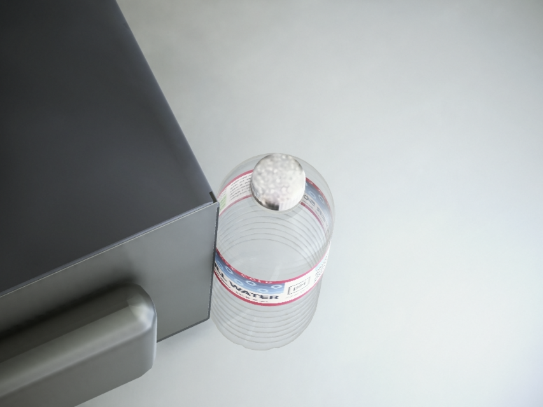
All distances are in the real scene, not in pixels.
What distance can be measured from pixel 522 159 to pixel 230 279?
241mm

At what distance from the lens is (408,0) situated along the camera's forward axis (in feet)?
4.711

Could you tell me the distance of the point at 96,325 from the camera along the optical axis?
3.900 feet

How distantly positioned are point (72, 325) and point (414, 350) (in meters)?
0.248

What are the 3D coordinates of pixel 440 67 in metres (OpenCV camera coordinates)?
(0.102, -0.083, 1.420)

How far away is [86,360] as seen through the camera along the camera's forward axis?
119.3 centimetres

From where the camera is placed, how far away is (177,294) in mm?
1264

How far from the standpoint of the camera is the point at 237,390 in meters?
1.338

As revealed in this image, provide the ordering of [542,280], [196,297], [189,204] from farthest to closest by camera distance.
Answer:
[542,280]
[196,297]
[189,204]

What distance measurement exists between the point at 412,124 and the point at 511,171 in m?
0.066

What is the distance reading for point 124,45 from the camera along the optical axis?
1192 mm

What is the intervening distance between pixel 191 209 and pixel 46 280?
0.261 feet

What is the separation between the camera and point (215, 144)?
1393 mm

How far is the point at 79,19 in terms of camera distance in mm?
1196

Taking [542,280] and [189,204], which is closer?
[189,204]

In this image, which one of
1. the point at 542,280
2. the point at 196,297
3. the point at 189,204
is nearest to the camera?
the point at 189,204

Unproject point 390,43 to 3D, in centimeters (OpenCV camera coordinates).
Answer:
(7.2, -9.7, 142.4)

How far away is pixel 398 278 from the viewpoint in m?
1.368

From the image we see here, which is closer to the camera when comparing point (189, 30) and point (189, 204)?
point (189, 204)

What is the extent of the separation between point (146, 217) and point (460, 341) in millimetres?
272

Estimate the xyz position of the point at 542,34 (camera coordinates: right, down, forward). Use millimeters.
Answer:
(166, -104, 1432)

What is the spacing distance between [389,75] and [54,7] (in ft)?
0.938
